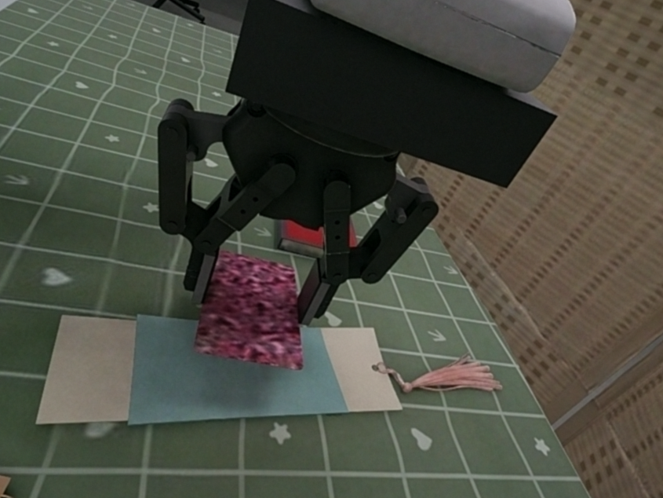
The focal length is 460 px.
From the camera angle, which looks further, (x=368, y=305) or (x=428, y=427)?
(x=368, y=305)

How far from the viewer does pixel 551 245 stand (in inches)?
23.96

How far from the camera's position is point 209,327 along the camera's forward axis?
0.244 meters

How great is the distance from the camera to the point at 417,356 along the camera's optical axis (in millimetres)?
353

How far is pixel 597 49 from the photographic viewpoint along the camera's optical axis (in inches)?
21.44

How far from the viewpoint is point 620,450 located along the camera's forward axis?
0.519m

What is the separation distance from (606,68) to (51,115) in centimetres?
59.3

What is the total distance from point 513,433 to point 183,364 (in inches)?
9.15

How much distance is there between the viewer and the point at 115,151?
1.358ft

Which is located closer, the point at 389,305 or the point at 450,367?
the point at 450,367

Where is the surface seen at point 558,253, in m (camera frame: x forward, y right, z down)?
(0.603, 0.293, 0.006)

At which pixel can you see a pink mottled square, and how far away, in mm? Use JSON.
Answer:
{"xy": [234, 304], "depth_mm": 264}

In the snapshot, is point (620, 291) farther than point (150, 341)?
Yes

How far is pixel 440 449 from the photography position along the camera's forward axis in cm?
29.2

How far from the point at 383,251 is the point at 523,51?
0.140m

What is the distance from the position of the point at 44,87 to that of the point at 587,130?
0.603 m

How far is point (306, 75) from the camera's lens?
120 mm

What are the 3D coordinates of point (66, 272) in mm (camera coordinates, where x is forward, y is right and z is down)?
(288, -168, 15)
